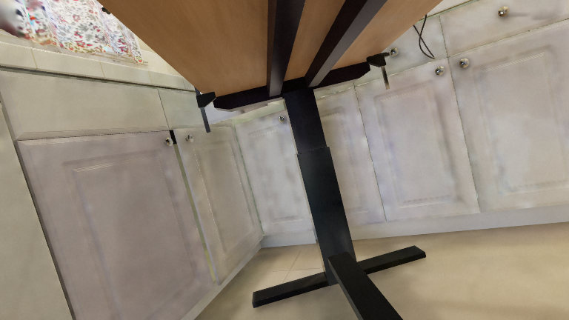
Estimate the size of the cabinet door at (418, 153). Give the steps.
Real size ~ 59.3 cm
Edges: (401, 72), (432, 217)
Size in pixels = sqrt((432 - 401)**2 + (217 - 72)**2) = 148 px
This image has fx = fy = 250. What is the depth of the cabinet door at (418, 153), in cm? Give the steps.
Depth = focal length * real size / size in pixels = 250 * 59.3 / 148 = 100.2 cm
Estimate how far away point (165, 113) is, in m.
0.923
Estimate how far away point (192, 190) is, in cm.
93.4
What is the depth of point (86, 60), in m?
0.691
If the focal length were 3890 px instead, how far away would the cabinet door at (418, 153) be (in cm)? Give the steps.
Depth = focal length * real size / size in pixels = 3890 * 59.3 / 148 = 1558.6 cm
